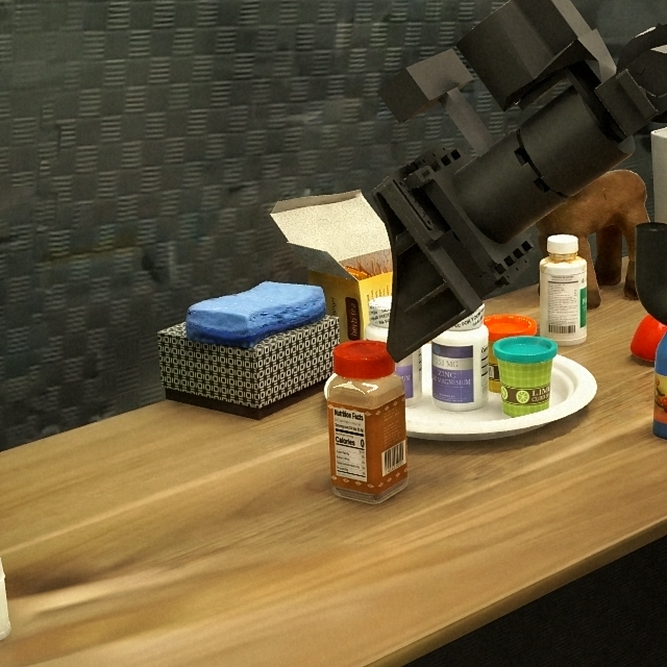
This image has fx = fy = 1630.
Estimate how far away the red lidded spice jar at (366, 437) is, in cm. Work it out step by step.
Real size ≈ 8.8 cm
Edge pixels: (365, 379), (369, 503)
Size in the image = √((369 − 365)² + (503 − 379)²) = 124 px
Distance from the camera = focal length × real size / size in the image = 1630 × 8.8 / 124 = 115.7 cm
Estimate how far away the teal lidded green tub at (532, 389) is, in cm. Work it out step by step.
Real size ≈ 3.9 cm
Edge pixels: (500, 388), (550, 388)
Size in the image = 550 − 500 = 50 px
Distance from the camera = focal length × real size / size in the image = 1630 × 3.9 / 50 = 127.1 cm
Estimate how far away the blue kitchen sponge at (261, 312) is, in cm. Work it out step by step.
Real size ≈ 12.3 cm
Edge pixels: (186, 336), (324, 294)
Size in the image = √((324 − 186)² + (336 − 294)²) = 144 px
Distance from the camera = focal length × real size / size in the image = 1630 × 12.3 / 144 = 139.2 cm
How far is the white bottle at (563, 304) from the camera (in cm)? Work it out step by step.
Real size ≈ 8.3 cm
Edge pixels: (563, 254), (563, 347)
Size in the image = 347 − 254 = 93 px
Distance from the camera = focal length × real size / size in the image = 1630 × 8.3 / 93 = 145.5 cm
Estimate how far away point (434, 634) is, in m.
0.953
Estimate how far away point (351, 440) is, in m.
1.128
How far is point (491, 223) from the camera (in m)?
1.037
